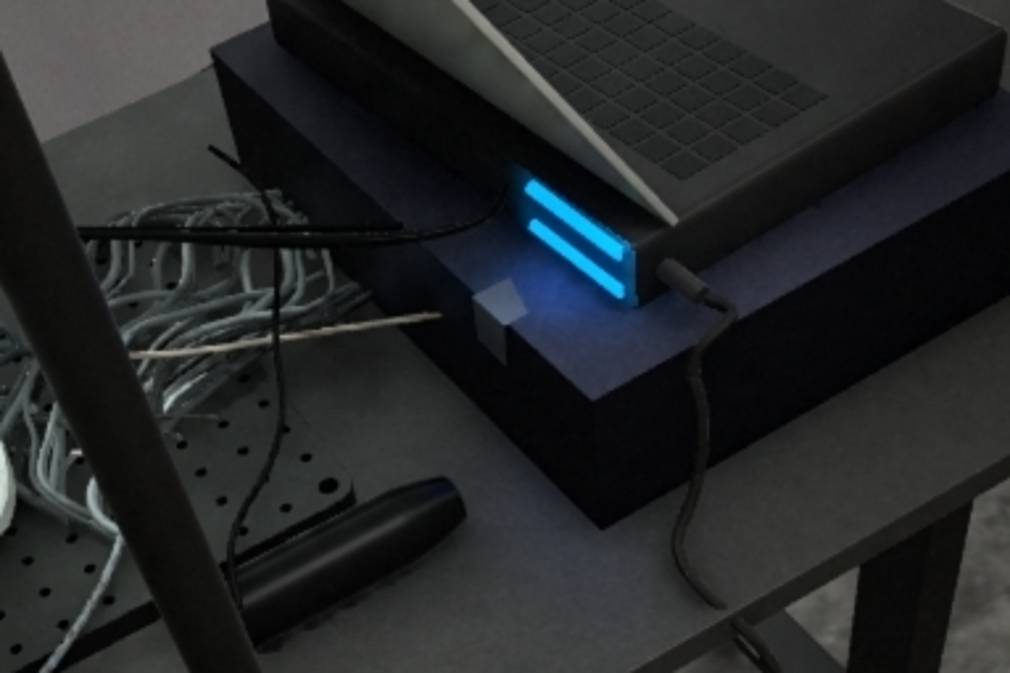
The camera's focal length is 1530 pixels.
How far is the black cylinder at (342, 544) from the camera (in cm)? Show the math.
True span ~ 3.8 cm
Opposite edges: (329, 520), (366, 588)
Span in pixels = sqrt((366 - 329)**2 + (588 - 520)**2) = 77 px
Distance from the camera = focal length * true span / span in pixels = 1530 * 3.8 / 77 = 75.5 cm
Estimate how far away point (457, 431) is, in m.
0.83
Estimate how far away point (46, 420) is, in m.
0.82
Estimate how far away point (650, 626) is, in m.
0.72
